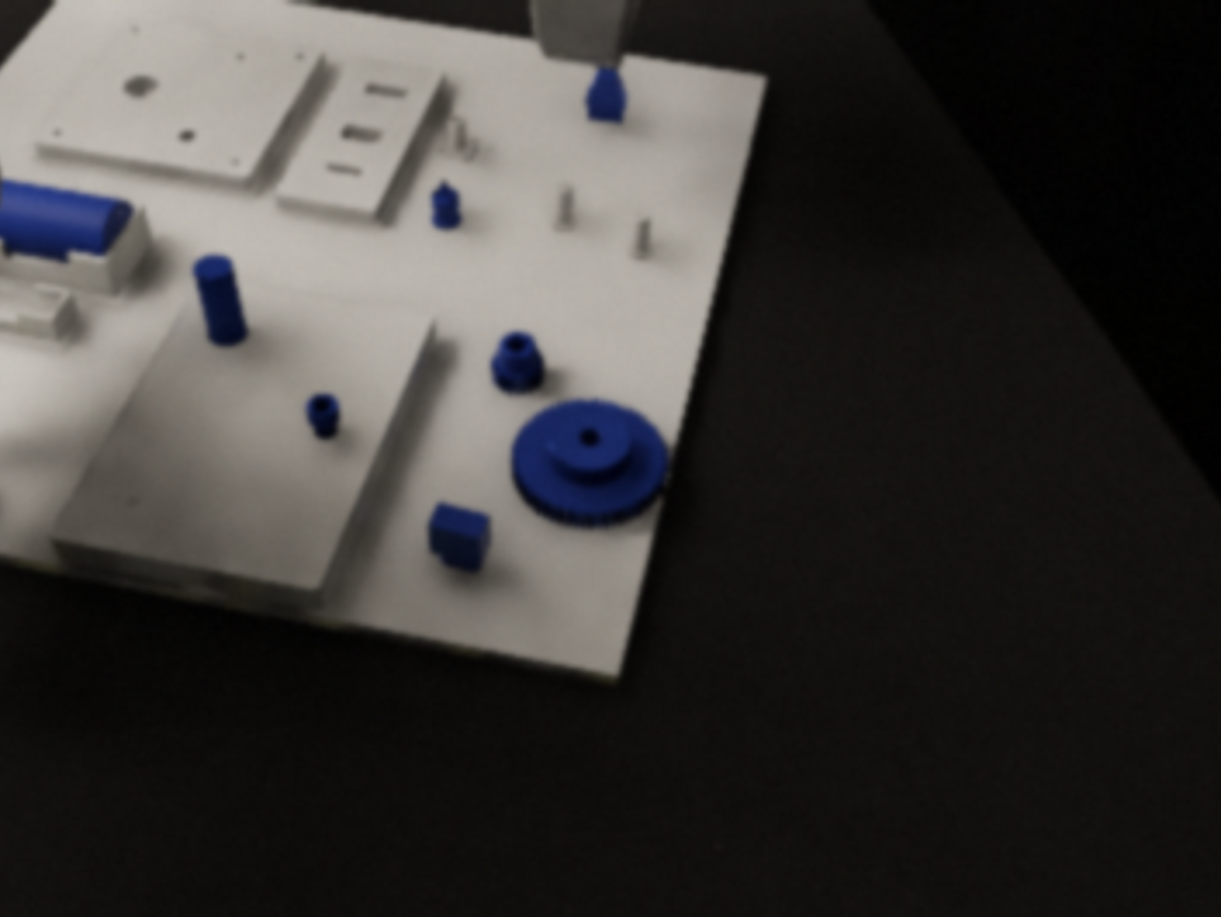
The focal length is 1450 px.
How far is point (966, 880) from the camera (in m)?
0.488
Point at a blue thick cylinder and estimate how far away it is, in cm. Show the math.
Location: (53, 226)
Opposite edges: (51, 259), (62, 191)
Span in pixels = √((62 - 51)² + (259 - 191)²) = 69 px
True span ≈ 3.0 cm
Distance from the camera = focal length × true span / span in pixels = 1450 × 3.0 / 69 = 63.0 cm
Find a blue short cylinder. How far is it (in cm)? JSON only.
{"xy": [216, 292], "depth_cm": 58.2}
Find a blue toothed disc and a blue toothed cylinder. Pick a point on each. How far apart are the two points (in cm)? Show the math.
Blue toothed disc: at (565, 468), depth ≈ 56.5 cm
Blue toothed cylinder: at (524, 354), depth ≈ 59.9 cm
Difference in the image plane ≈ 5.1 cm
Depth difference = 59.9 - 56.5 = 3.4 cm
Straight-line distance = √(difference in the image plane² + depth difference²) = √(5.1² + 3.4²) = 6.1 cm
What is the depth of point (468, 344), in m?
0.630
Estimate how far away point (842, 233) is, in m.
0.699
